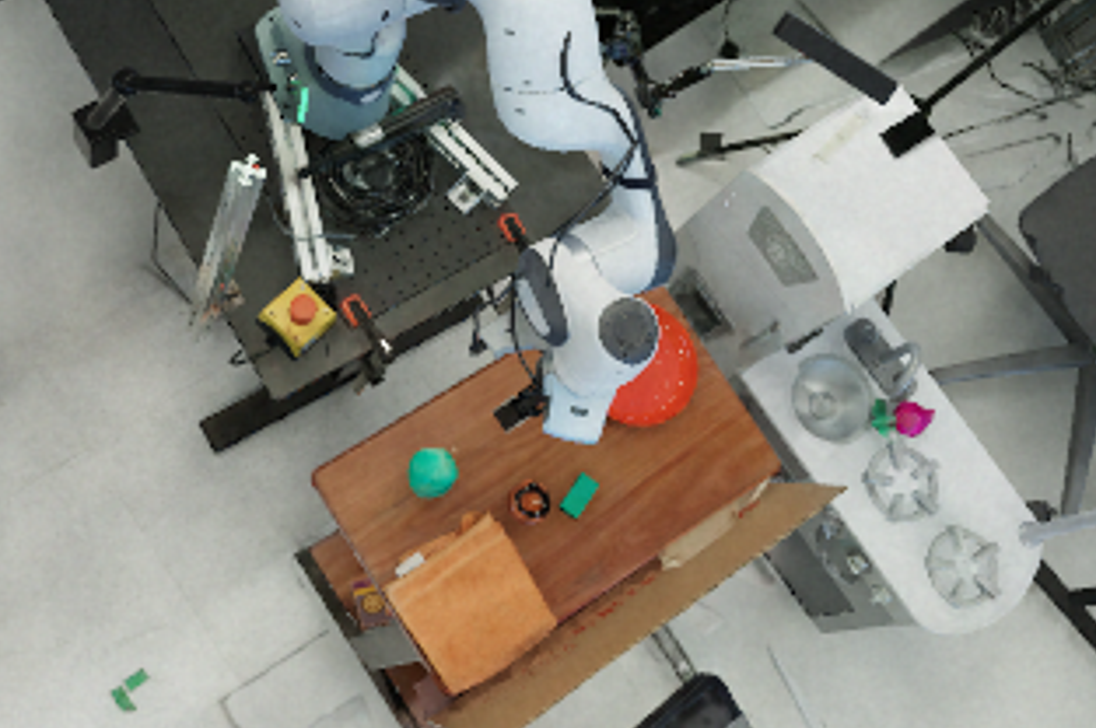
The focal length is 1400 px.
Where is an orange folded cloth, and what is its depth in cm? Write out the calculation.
Location: (488, 614)
Opposite edges: (430, 539), (511, 663)
Apparent size = √((511 - 430)² + (663 - 539)²) = 148 px
Actual size ≈ 19.3 cm
Depth = focal length × actual size / apparent size = 1400 × 19.3 / 148 = 182.6 cm
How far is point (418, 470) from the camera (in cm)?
185.4
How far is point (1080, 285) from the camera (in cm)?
253.2
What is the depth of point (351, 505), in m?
1.879
